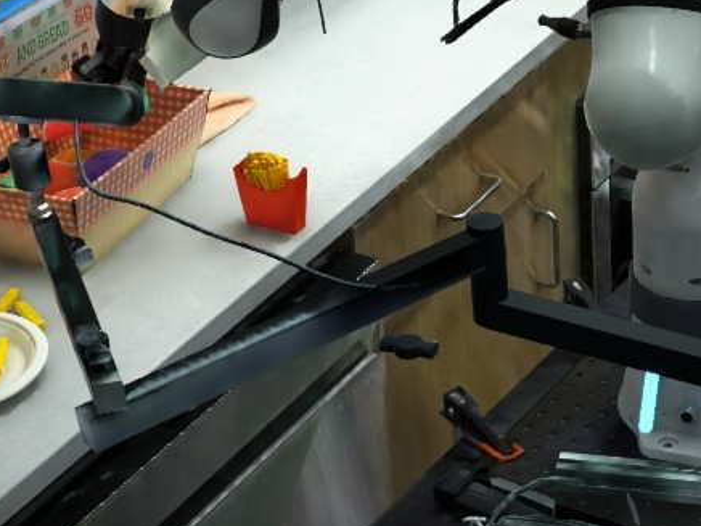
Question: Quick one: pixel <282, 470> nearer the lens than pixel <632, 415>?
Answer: no

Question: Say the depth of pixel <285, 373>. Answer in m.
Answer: The range from the camera to pixel <285, 373> is 2.21 m.

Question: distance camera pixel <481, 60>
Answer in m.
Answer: The distance from the camera to pixel <481, 60> is 2.59 m.

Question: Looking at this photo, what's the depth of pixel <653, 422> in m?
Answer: Relative to the camera, pixel <653, 422> sits at a depth of 1.93 m.

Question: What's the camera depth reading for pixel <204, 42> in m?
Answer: Pixel <204, 42> is at a depth of 2.03 m.

